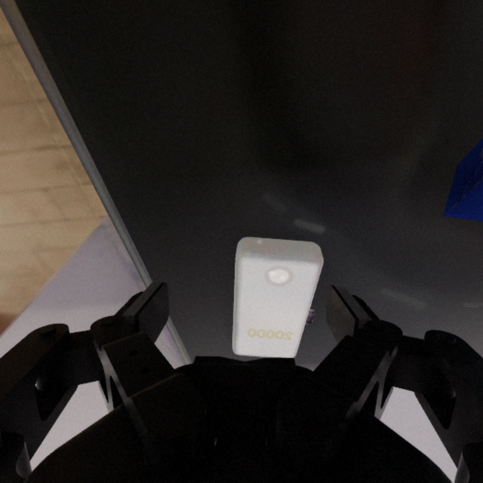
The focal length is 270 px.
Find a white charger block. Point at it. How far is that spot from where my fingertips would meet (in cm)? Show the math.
Where the fingertips would meet: pixel (247, 296), depth ~ 15.0 cm
White charger block: pixel (283, 295), depth ~ 23.9 cm
Ahead = object depth - fingertip depth = 23.9 - 15.0 = 8.9 cm
Right of the fingertips ~ 3.2 cm
Down from the fingertips ~ 1.8 cm
Total distance = sqrt(ahead**2 + right**2 + down**2) = sqrt(8.9**2 + 3.2**2 + 1.8**2) = 9.6 cm
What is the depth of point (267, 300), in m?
0.24
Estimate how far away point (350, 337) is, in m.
0.08
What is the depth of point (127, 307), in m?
0.12
